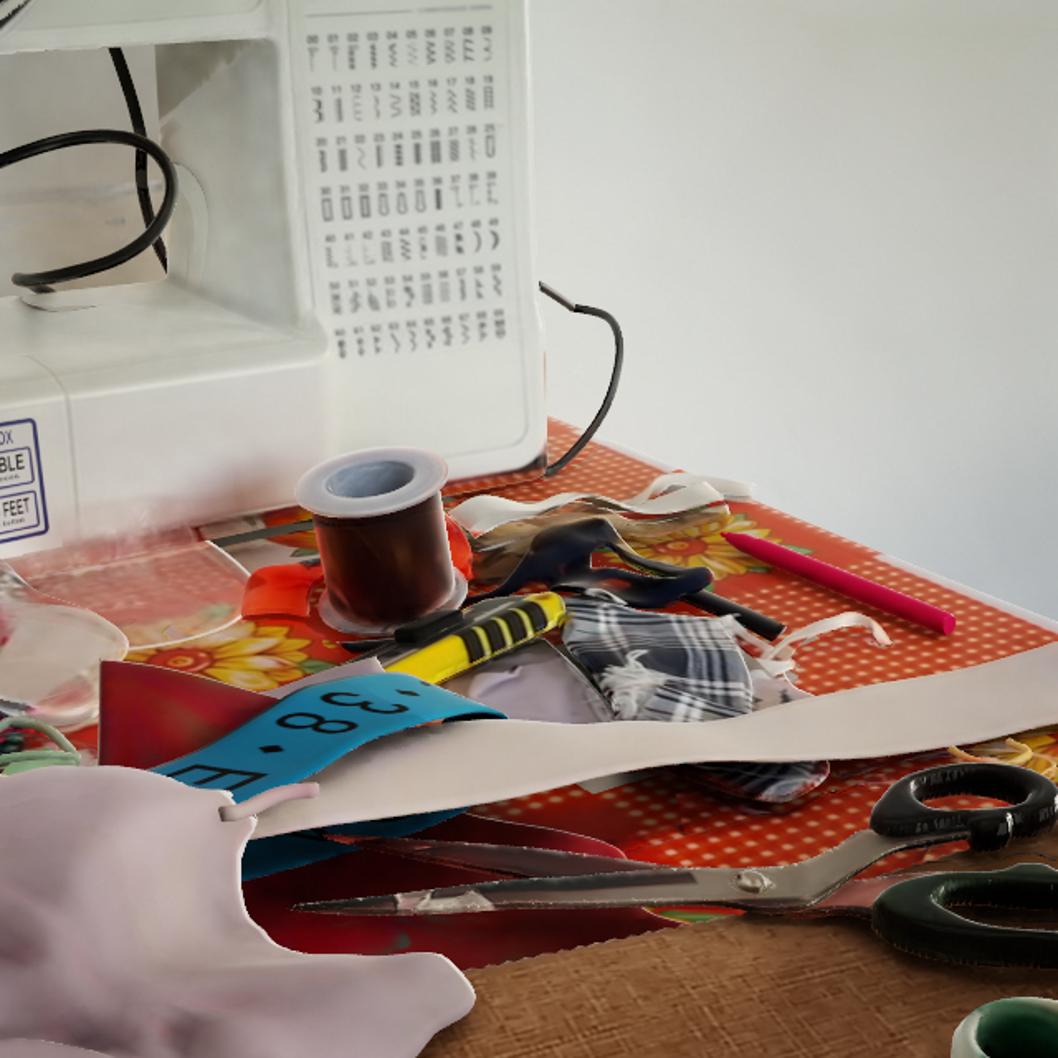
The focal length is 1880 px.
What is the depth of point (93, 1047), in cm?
41.2
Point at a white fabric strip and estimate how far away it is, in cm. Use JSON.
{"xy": [405, 784], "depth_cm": 54.5}
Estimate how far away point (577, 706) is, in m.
0.65
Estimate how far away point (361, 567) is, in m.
0.72
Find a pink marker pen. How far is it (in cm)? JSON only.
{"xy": [911, 615], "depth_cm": 73.5}
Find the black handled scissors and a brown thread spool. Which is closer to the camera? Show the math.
Black handled scissors: pixel (893, 900), depth ≈ 49.8 cm
Brown thread spool: pixel (390, 529), depth ≈ 71.2 cm
Depths: 49.8 < 71.2
Answer: black handled scissors
